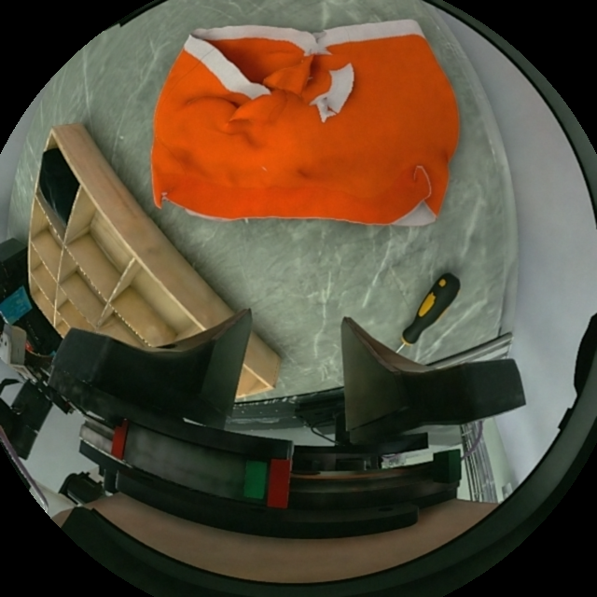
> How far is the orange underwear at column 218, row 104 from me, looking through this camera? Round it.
approximately 12 cm
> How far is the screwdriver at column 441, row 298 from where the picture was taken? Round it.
approximately 20 cm
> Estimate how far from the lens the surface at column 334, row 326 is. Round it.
approximately 27 cm
